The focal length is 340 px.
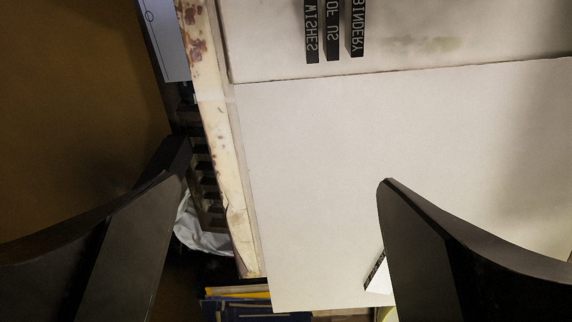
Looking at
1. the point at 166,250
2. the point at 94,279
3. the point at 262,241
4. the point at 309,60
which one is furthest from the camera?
the point at 262,241

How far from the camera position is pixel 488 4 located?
0.181 metres

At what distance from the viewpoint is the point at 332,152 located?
0.228 metres

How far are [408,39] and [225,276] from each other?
2.625 ft

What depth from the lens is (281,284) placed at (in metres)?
0.300

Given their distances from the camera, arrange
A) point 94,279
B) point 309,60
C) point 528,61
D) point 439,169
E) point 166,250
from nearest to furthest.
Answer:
point 94,279 → point 166,250 → point 309,60 → point 528,61 → point 439,169

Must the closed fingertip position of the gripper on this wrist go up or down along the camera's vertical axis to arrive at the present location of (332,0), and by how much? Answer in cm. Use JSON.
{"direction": "up", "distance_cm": 7.9}

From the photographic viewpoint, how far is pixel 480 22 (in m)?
0.186

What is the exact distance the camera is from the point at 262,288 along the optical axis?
852mm

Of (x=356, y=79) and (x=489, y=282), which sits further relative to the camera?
(x=356, y=79)

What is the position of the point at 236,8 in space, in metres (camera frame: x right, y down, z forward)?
(-0.026, -0.081, 0.182)

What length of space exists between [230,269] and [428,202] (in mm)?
840

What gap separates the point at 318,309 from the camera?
319mm

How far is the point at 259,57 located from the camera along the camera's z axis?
196 millimetres

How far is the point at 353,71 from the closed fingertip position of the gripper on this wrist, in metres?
0.093

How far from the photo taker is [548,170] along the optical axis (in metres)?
0.235

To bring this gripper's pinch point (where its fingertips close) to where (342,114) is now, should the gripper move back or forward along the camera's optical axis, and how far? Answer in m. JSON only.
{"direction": "forward", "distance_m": 0.073}

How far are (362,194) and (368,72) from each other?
8.9 centimetres

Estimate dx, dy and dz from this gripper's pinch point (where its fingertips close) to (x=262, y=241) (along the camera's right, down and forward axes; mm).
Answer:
(-15, 59, 131)

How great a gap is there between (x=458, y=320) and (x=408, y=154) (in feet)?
0.522

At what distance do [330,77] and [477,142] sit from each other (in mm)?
108

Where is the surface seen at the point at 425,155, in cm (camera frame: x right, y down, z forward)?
(9.3, -0.4, 22.9)

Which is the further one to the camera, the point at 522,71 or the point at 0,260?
the point at 522,71

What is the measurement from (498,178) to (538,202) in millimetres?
42

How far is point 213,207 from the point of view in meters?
0.742

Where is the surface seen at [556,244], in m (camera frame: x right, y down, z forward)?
(0.215, 0.067, 0.273)

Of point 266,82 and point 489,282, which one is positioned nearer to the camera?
point 489,282
